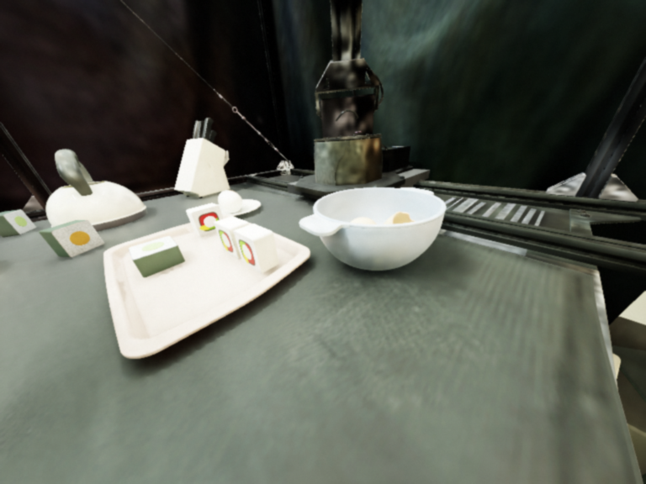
Q1. depth of the knife block at (x=199, y=156)
A1. 0.467 metres

Q2. How far does the dark green block at (x=161, y=259) sit from the kettle at (x=88, y=199)?
A2. 0.261 metres

Q3. The white colander bowl at (x=352, y=242) is how far from the camera?
A3. 0.150 metres

Q4. Okay, point (x=251, y=79) versus the tray at (x=148, y=303): which one's closer to the camera?
A4. The tray at (x=148, y=303)

